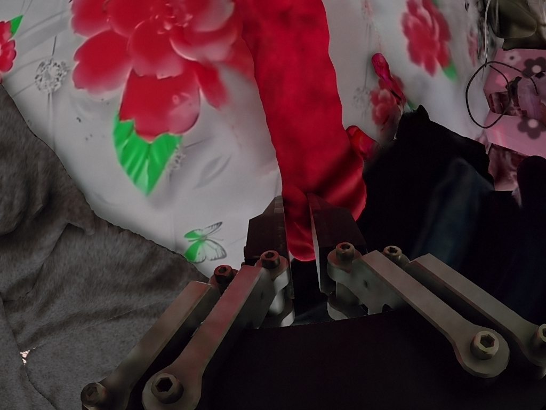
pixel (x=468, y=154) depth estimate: 10.1 in
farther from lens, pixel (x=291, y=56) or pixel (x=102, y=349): pixel (x=102, y=349)
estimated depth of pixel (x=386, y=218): 10.8 in
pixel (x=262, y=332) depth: 2.1 in
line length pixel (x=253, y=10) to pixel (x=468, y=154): 11.1 in
